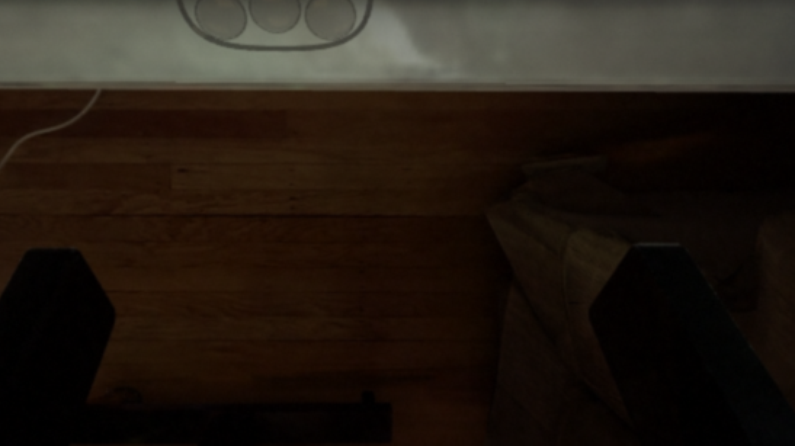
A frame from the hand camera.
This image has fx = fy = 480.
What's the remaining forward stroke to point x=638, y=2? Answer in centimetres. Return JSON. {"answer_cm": 9.3}
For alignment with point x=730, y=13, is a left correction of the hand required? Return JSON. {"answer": false}
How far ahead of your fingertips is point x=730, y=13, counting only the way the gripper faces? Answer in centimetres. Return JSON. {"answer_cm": 9.1}
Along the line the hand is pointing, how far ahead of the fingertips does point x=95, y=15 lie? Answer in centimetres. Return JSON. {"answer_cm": 9.2}
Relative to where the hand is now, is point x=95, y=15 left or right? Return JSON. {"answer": "left"}
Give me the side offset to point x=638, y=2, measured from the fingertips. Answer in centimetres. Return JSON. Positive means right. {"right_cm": 9.5}
